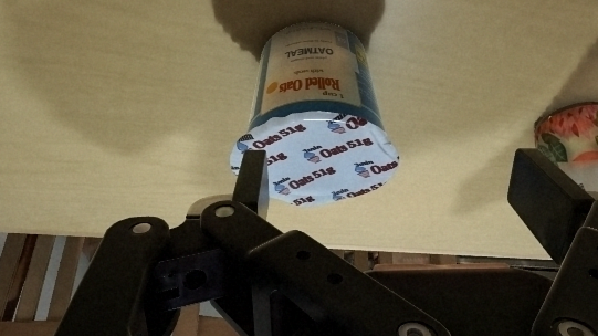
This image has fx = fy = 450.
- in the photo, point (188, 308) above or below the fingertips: below
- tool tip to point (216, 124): 22.4 centimeters
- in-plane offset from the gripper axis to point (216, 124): left: 10.2 centimeters, down: 5.8 centimeters
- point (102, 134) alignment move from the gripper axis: left: 19.7 centimeters, down: 6.8 centimeters
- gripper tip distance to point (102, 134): 28.6 centimeters
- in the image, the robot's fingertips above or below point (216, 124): below
